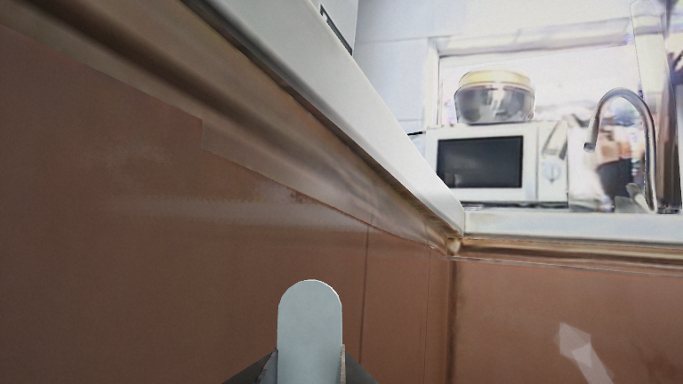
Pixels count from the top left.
Comparing point (x=257, y=377) with point (x=307, y=308), the nearer to the camera is point (x=257, y=377).
The distance between the lens and point (x=292, y=363) is 0.092 meters.
The estimated depth of point (x=309, y=376) from the camera is 0.092 meters.
The distance from the camera to point (x=316, y=327) comes out to 0.094 meters.
The camera is separated from point (x=283, y=361) by 0.092 meters.
The camera is separated from point (x=291, y=302) by 0.095 meters.
